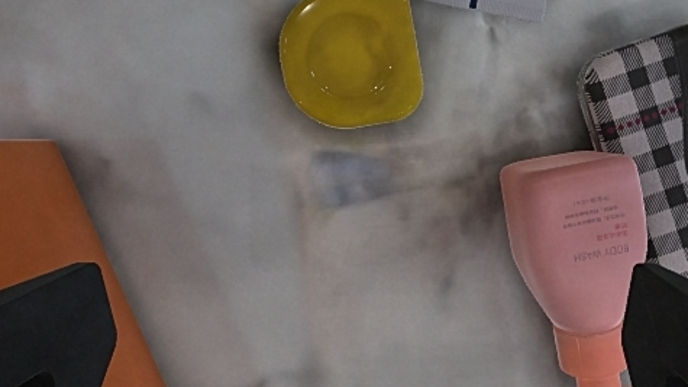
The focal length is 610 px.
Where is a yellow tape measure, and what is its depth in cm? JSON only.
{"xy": [351, 67], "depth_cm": 20.7}
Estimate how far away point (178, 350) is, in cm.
22.0
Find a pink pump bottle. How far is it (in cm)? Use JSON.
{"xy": [591, 251], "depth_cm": 19.7}
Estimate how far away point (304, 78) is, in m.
0.204
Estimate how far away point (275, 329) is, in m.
0.224
